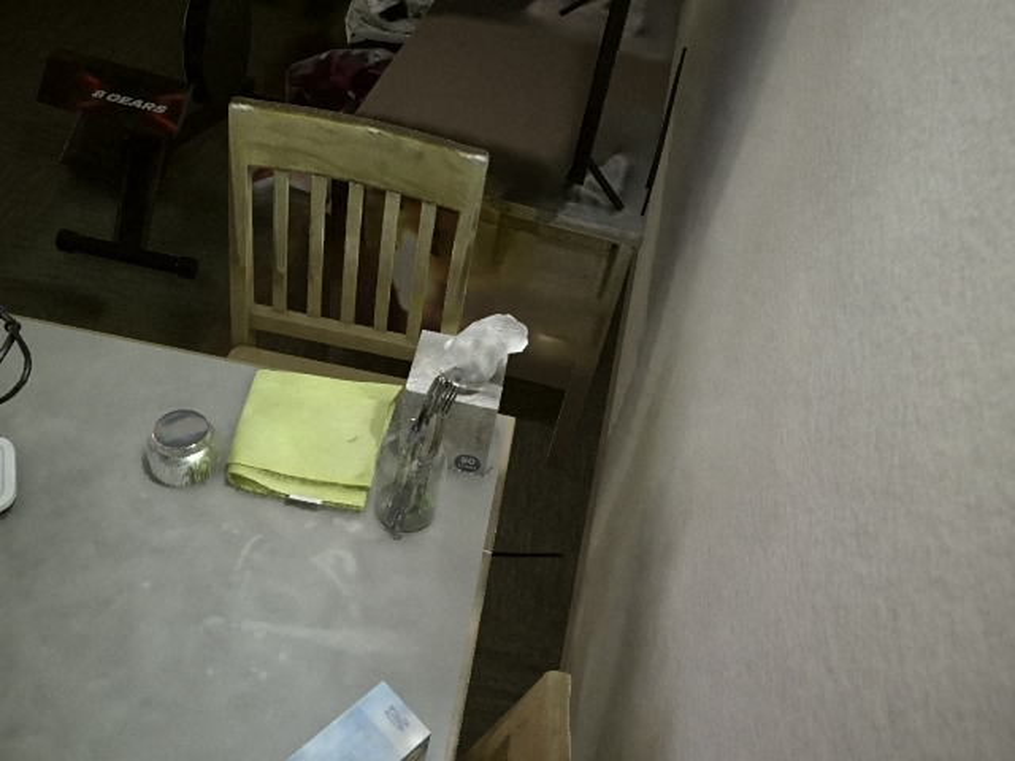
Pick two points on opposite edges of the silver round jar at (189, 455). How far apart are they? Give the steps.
Actual size ≈ 7.9 cm
Endpoints: (149, 462), (220, 450)
Size in the image = √((220 - 149)² + (462 - 450)²) = 72 px
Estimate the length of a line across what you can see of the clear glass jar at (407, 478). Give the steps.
Actual size ≈ 7.9 cm
Endpoints: (374, 476), (445, 481)
Size in the image = √((445 - 374)² + (481 - 476)²) = 71 px
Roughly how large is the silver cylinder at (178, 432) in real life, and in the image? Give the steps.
Actual size ≈ 6.0 cm
Endpoints: (154, 432), (208, 432)
Size in the image = 208 - 154 = 54 px
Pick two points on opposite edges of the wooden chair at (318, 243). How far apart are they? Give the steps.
Actual size ≈ 41.4 cm
Endpoints: (228, 228), (469, 270)
Size in the image = √((469 - 228)² + (270 - 228)²) = 245 px
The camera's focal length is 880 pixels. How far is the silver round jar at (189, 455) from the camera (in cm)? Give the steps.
Depth = focal length × actual size / size in the image = 880 × 7.9 / 72 = 96.6 cm
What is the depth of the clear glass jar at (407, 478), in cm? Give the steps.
Depth = focal length × actual size / size in the image = 880 × 7.9 / 71 = 97.9 cm
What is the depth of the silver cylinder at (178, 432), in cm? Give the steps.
Depth = focal length × actual size / size in the image = 880 × 6.0 / 54 = 97.8 cm
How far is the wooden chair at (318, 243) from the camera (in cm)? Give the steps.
Depth = focal length × actual size / size in the image = 880 × 41.4 / 245 = 148.7 cm
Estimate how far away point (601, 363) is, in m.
2.423
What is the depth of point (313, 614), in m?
0.954
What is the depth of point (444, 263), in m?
1.799
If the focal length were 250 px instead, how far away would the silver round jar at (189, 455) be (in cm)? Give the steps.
Depth = focal length × actual size / size in the image = 250 × 7.9 / 72 = 27.4 cm
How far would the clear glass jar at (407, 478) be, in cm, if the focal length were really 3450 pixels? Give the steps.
Depth = focal length × actual size / size in the image = 3450 × 7.9 / 71 = 383.9 cm
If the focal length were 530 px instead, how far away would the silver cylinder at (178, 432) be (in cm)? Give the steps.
Depth = focal length × actual size / size in the image = 530 × 6.0 / 54 = 58.9 cm
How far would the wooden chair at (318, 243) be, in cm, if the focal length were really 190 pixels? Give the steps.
Depth = focal length × actual size / size in the image = 190 × 41.4 / 245 = 32.1 cm
